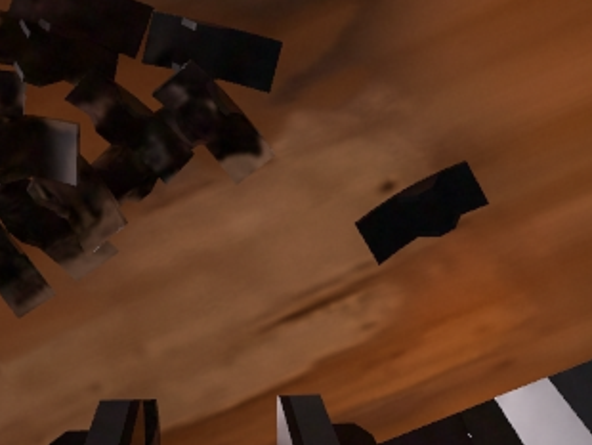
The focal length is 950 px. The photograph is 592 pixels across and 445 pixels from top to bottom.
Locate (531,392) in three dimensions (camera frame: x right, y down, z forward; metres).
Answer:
(0.118, 0.085, 0.497)

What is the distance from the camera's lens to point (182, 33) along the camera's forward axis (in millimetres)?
213

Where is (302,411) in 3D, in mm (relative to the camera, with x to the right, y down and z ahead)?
(1, 29, 147)

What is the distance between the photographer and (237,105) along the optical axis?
0.713ft

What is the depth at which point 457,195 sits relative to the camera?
0.762 ft

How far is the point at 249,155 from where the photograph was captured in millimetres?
220

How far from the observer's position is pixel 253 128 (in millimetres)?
218

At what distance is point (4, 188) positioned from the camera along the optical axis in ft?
0.713

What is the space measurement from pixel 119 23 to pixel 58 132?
1.11 inches

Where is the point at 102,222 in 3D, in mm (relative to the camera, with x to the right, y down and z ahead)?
(-44, 0, 213)

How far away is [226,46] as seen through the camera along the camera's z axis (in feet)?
0.707

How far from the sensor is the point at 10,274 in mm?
224

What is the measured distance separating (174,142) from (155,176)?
0.038ft

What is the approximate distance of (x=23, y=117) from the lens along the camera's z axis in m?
0.211
